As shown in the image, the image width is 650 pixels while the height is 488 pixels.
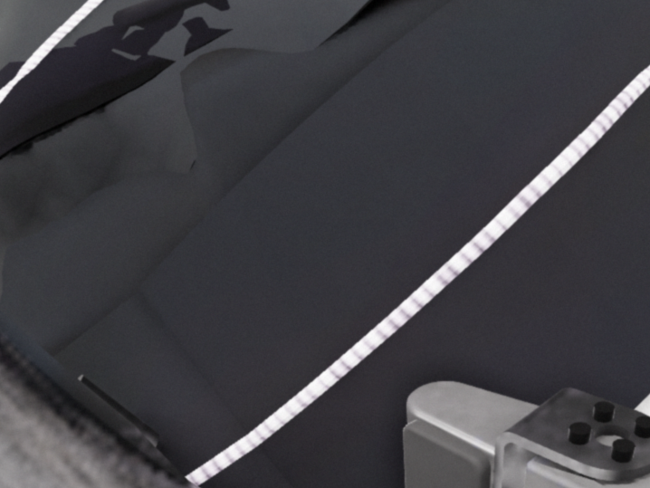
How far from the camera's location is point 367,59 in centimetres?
13.4

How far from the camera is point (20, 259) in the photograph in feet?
0.51

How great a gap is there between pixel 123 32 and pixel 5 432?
154mm

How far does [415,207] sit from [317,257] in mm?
25

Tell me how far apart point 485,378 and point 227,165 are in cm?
7.9

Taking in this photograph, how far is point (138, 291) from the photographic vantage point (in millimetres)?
138

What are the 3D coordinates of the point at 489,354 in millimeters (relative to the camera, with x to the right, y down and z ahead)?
(38, 25, 125)

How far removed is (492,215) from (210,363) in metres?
0.07

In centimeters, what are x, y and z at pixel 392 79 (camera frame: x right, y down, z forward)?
(1.5, -3.8, 12.6)

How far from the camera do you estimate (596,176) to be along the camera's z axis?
0.12m

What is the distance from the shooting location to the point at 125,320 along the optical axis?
0.14 meters

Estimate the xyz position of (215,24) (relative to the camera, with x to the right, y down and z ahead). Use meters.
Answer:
(-0.029, -0.058, 0.141)

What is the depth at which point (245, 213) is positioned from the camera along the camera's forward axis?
5.17 inches

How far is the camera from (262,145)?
5.28 inches

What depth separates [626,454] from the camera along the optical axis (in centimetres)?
7.3

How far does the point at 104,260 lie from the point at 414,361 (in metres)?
0.09

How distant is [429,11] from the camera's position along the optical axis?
0.446 feet
